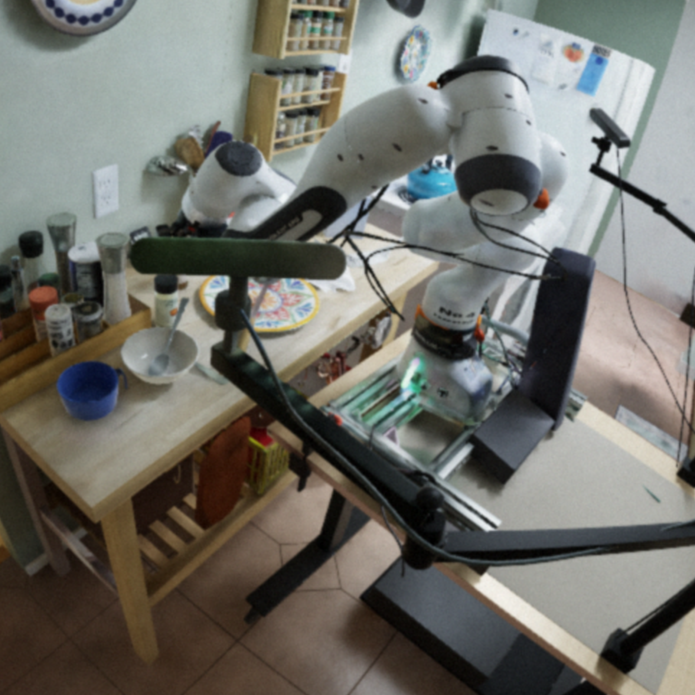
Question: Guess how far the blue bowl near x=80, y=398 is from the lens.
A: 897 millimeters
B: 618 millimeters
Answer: A

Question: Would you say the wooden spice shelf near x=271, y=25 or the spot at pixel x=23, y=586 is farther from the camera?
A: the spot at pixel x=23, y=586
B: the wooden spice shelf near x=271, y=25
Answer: A

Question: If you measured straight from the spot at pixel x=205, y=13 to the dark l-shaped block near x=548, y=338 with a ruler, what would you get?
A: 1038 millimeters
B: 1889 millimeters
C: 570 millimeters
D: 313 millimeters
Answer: A

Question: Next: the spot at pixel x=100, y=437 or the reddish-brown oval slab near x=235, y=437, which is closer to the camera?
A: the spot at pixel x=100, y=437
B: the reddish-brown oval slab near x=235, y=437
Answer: A

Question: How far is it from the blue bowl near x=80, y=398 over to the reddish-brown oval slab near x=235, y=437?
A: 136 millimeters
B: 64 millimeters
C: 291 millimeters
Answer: C

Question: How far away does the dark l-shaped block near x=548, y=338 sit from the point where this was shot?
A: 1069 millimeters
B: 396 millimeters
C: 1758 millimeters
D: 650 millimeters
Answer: A

